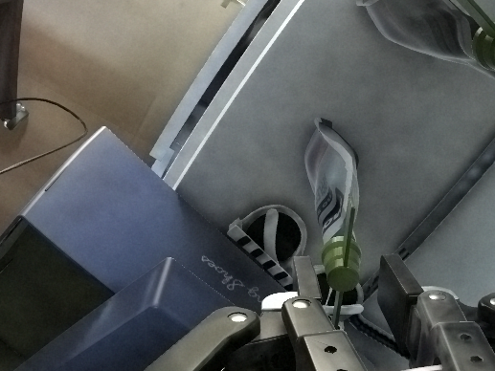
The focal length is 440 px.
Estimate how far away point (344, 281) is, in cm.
17.0
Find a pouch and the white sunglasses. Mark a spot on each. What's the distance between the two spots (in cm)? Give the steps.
Pouch: pixel (468, 39), depth: about 13.9 cm
White sunglasses: pixel (269, 225), depth: about 28.7 cm
Gap across the image: about 10.2 cm
Depth gap = 28.7 - 13.9 = 14.8 cm
Total distance = sqrt(gap across the image^2 + depth gap^2) = sqrt(10.2^2 + 14.8^2) = 18.0 cm
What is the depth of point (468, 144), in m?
0.28
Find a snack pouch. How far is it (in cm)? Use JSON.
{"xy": [334, 215], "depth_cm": 19.9}
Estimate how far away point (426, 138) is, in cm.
27.3
